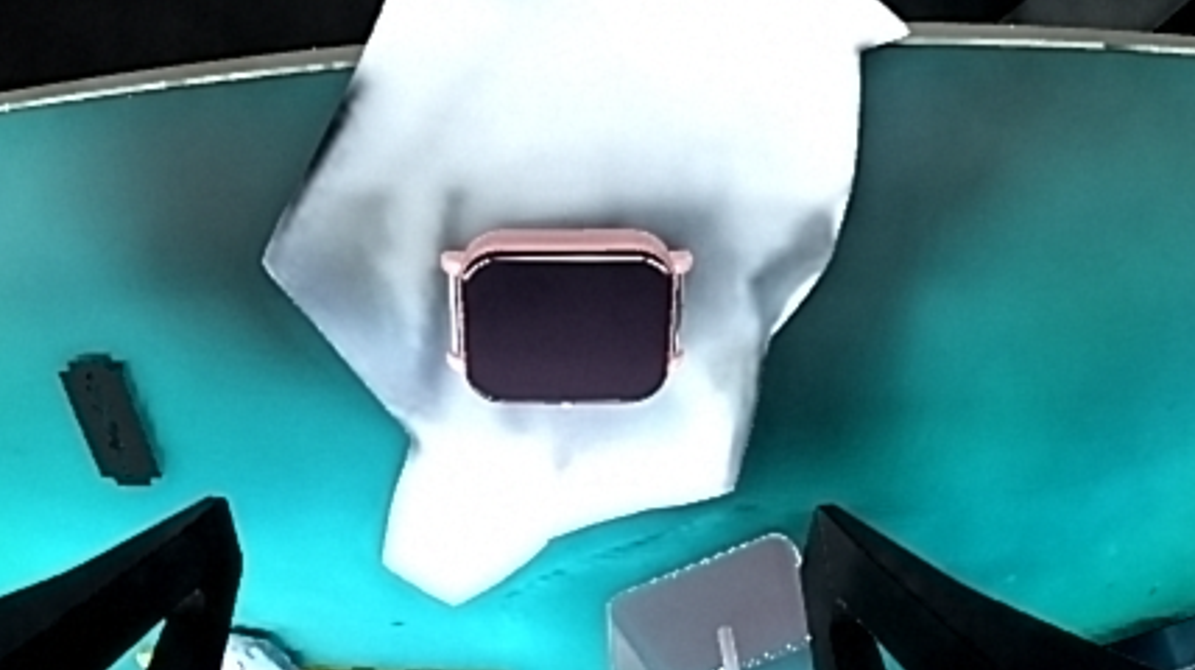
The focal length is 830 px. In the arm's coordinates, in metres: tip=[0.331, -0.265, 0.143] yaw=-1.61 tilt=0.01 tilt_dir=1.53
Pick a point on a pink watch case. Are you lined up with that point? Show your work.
Pink watch case: at (618, 336)
Going straight down, the gripper lands at: (532, 325)
Offset right in the picture ≈ 0.019 m
Offset up in the picture ≈ -0.002 m
Picture right, in the arm's axes = (cos(yaw), sin(yaw)) = (cos(-1.61), sin(-1.61)) = (-0.039, -0.999)
Picture up, in the arm's axes = (-sin(yaw), cos(yaw)) = (0.999, -0.039)
Move = offset right × picture right + offset up × picture up = 0.019 × (-0.039, -0.999) + (-0.002) × (0.999, -0.039) = (-0.003, -0.019) m
Target = tip + move = (0.331, -0.265) + (-0.003, -0.019) = (0.328, -0.284) m
Distance to move = √((-0.003)² + (-0.019)²) = 0.019 m
Lined up (within 0.02 m)? 0.019 < 0.02, so yes
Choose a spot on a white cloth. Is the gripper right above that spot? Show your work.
White cloth: at (621, 71)
Going straight down, the gripper lands at: (532, 325)
Offset right in the picture ≈ 0.018 m
Offset up in the picture ≈ 0.053 m
Picture right, in the arm's axes = (cos(yaw), sin(yaw)) = (cos(-1.61), sin(-1.61)) = (-0.039, -0.999)
Picture up, in the arm's axes = (-sin(yaw), cos(yaw)) = (0.999, -0.039)
Move = offset right × picture right + offset up × picture up = 0.018 × (-0.039, -0.999) + 0.053 × (0.999, -0.039) = (0.052, -0.020) m
Target = tip + move = (0.331, -0.265) + (0.052, -0.020) = (0.383, -0.285) m
Distance to move = √(0.052² + (-0.020)²) = 0.056 m
Lined up (within 0.02 m)? 0.056 ≥ 0.02, so no
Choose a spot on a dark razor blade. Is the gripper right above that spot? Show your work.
Dark razor blade: at (76, 369)
Going straight down, the gripper lands at: (532, 325)
Offset right in the picture ≈ -0.125 m
Offset up in the picture ≈ -0.026 m
Picture right, in the arm's axes = (cos(yaw), sin(yaw)) = (cos(-1.61), sin(-1.61)) = (-0.039, -0.999)
Picture up, in the arm's axes = (-sin(yaw), cos(yaw)) = (0.999, -0.039)
Move = offset right × picture right + offset up × picture up = -0.125 × (-0.039, -0.999) + (-0.026) × (0.999, -0.039) = (-0.021, 0.126) m
Target = tip + move = (0.331, -0.265) + (-0.021, 0.126) = (0.310, -0.139) m
Distance to move = √((-0.021)² + 0.126²) = 0.128 m
Lined up (within 0.02 m)? 0.128 ≥ 0.02, so no
